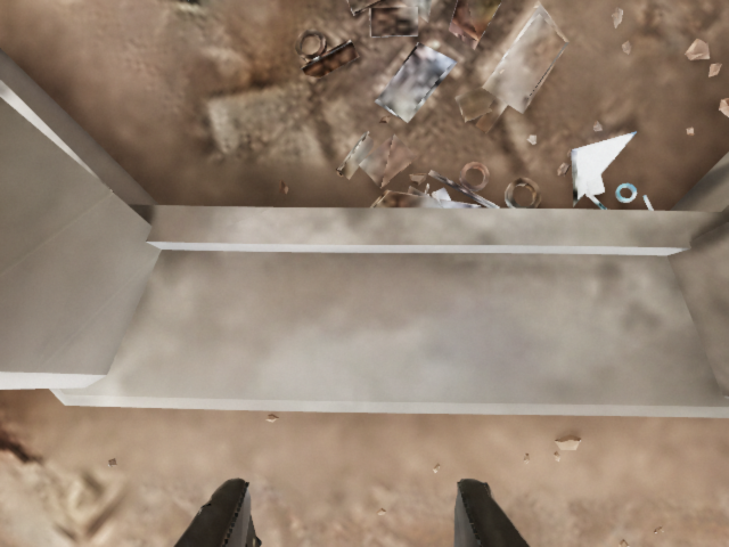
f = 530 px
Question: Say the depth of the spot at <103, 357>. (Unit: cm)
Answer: 14.5 cm.

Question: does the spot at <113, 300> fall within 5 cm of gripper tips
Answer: No.

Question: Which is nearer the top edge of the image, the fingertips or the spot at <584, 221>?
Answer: The spot at <584, 221>.

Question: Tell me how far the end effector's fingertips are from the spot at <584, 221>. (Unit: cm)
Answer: 9.4 cm.

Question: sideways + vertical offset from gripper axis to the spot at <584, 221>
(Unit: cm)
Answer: 6.1 cm right, then 2.7 cm up.

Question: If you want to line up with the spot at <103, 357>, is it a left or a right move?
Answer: Left.

